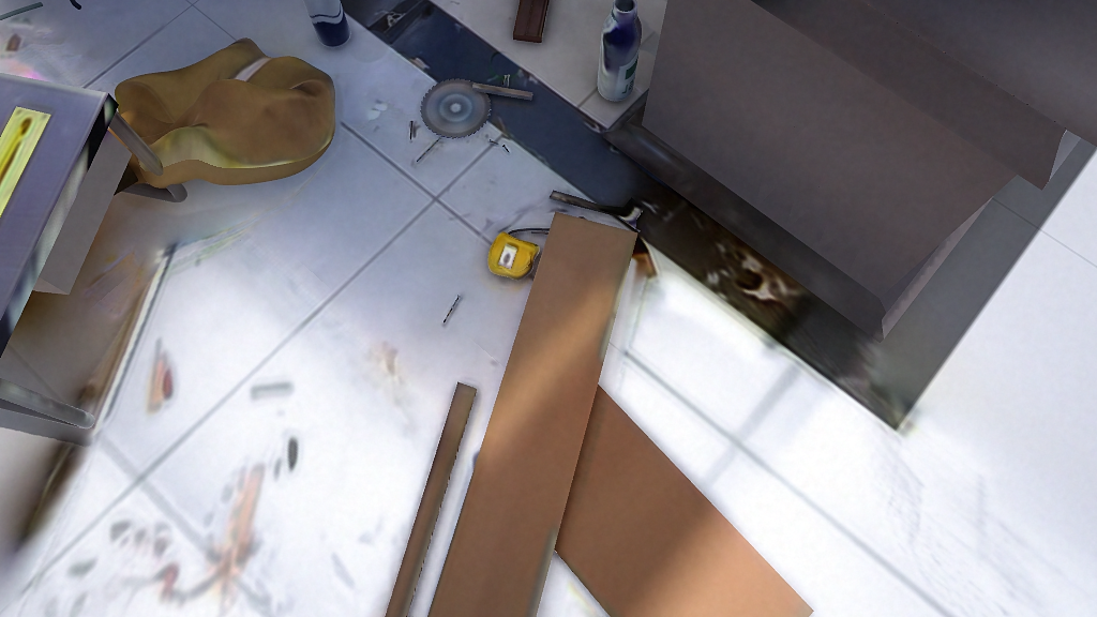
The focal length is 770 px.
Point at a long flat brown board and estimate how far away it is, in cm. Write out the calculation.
Position in the image: (580, 264)
Opposite edges: (491, 412), (582, 440)
Apparent size = √((582 - 491)² + (440 - 412)²) = 95 px
Physical size ≈ 13.4 cm
Depth = focal length · physical size / apparent size = 770 · 13.4 / 95 = 108.6 cm
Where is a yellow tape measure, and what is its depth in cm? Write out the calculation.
Position in the image: (500, 256)
Opposite edges: (495, 239), (535, 257)
Apparent size = √((535 - 495)² + (257 - 239)²) = 44 px
Physical size ≈ 6.9 cm
Depth = focal length · physical size / apparent size = 770 · 6.9 / 44 = 120.8 cm
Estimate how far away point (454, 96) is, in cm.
131.0
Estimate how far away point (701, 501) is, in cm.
106.9
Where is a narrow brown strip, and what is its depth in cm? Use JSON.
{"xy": [461, 414], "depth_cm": 111.1}
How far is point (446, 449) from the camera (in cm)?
109.3
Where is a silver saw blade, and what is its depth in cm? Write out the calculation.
Position in the image: (445, 100)
Opposite edges: (428, 128), (478, 91)
Apparent size = √((478 - 428)² + (128 - 91)²) = 62 px
Physical size ≈ 11.0 cm
Depth = focal length · physical size / apparent size = 770 · 11.0 / 62 = 136.6 cm
